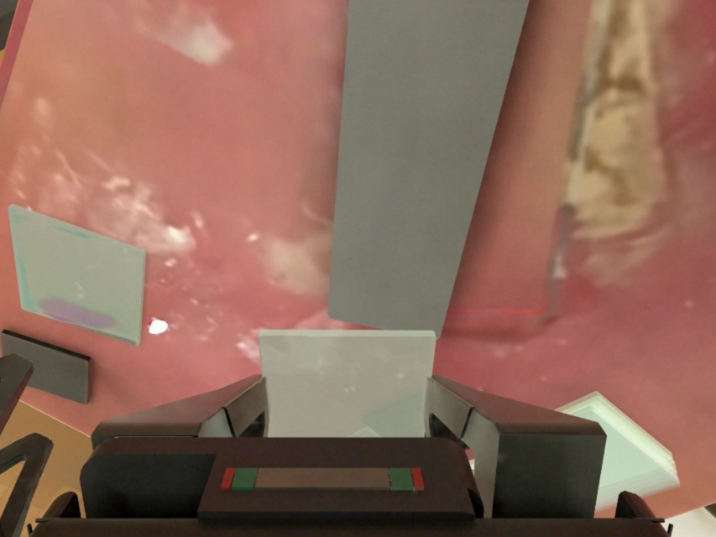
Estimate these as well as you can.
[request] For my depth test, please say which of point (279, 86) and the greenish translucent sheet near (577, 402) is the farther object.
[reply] My answer is the greenish translucent sheet near (577, 402).
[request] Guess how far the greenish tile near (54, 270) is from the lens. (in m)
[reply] About 0.296 m.
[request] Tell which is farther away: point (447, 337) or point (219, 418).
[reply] That's point (447, 337).
